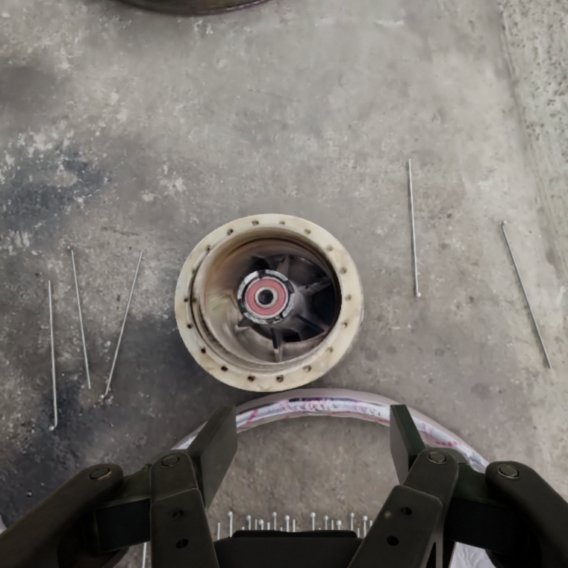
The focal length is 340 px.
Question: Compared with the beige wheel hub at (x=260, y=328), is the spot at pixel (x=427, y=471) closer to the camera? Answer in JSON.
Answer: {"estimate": true}

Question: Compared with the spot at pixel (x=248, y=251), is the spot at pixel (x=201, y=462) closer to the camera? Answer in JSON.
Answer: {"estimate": true}

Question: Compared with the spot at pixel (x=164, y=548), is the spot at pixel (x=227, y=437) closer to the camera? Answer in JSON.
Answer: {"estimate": false}

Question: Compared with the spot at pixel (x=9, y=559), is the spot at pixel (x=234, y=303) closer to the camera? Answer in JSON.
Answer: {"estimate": false}

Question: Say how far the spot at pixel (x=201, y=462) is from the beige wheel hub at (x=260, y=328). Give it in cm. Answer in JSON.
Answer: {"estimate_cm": 24.4}

